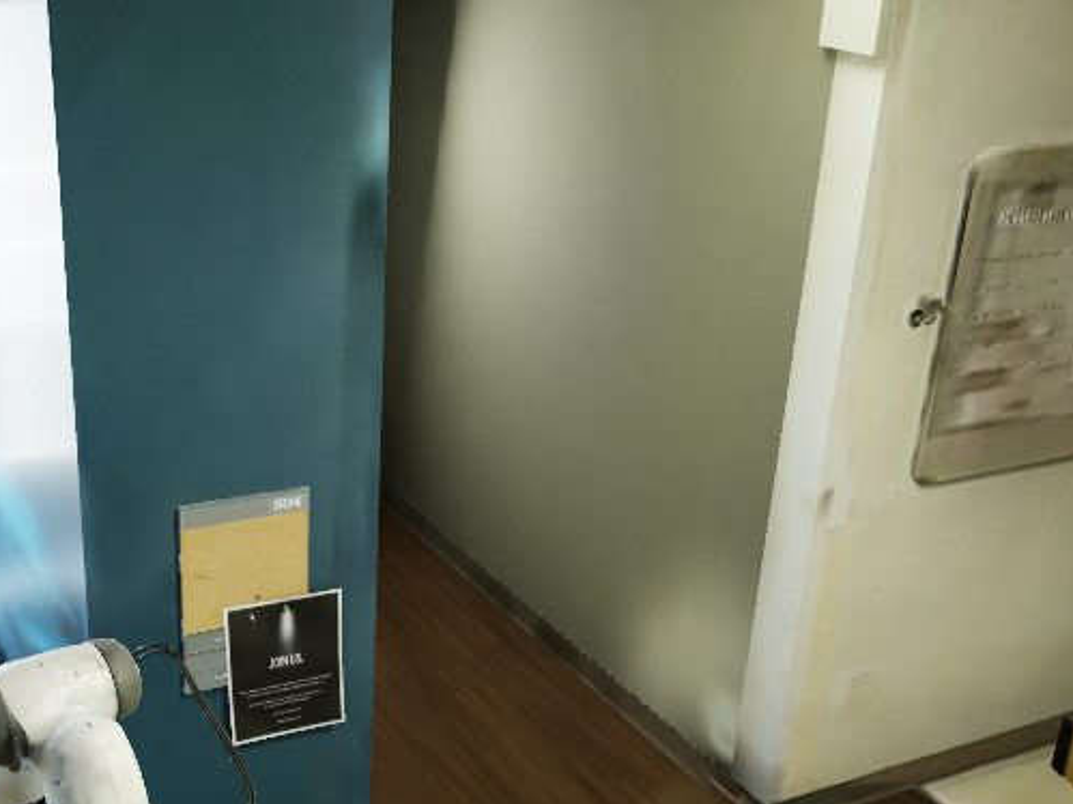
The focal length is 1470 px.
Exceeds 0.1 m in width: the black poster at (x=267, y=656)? Yes
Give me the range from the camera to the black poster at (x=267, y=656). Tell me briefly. 2.63 m.
